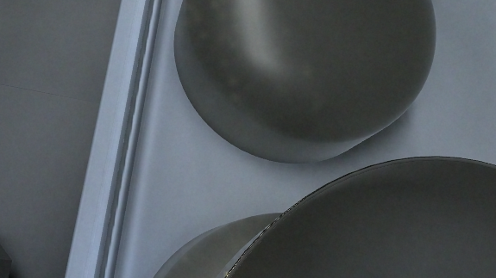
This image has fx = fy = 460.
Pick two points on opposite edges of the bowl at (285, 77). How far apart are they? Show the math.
True size: about 12.2 cm
Edge pixels: (174, 35), (436, 35)
Size in pixels = 436 - 174 = 262 px
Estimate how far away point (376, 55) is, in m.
0.197
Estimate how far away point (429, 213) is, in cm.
12.4
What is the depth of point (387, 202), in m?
0.121
